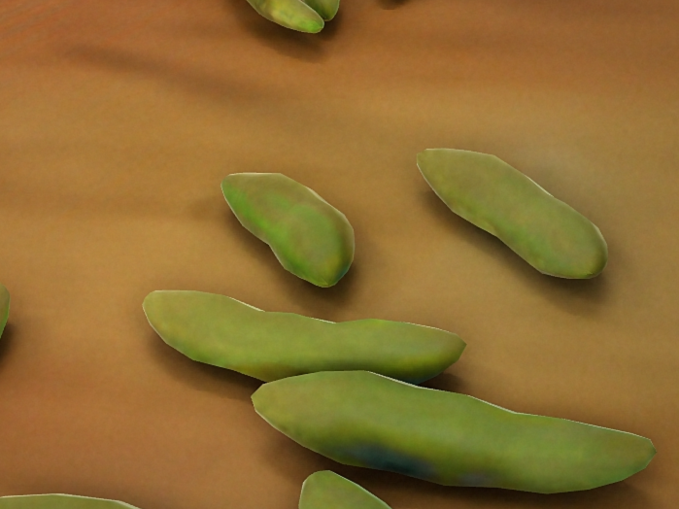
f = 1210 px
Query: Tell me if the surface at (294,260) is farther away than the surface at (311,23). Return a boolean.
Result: false
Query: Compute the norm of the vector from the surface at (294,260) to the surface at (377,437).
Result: 1.6 inches
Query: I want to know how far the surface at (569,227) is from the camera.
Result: 6.8 inches
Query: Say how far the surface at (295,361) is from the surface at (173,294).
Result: 0.9 inches
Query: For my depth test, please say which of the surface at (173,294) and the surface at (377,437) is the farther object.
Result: the surface at (173,294)
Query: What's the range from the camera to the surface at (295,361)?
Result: 6.3 inches
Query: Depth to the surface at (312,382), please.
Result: 5.9 inches
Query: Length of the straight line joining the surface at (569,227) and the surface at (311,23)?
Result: 3.5 inches
